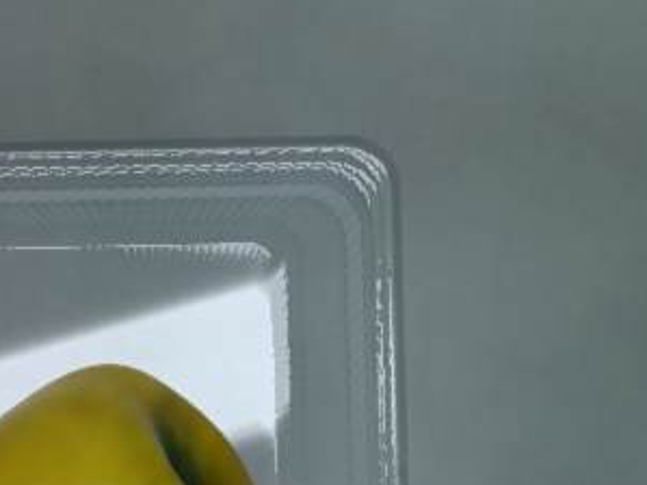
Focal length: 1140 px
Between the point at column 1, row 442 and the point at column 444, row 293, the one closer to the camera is the point at column 1, row 442.
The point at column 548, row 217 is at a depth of 42.3 cm.
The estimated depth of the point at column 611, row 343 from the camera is 42.3 cm.
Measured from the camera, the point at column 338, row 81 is 41.9 cm away.
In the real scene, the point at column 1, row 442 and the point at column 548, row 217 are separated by 24.2 cm, point to point.
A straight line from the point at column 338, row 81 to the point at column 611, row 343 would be 13.8 cm long.
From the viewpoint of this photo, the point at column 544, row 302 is 42.1 cm away.
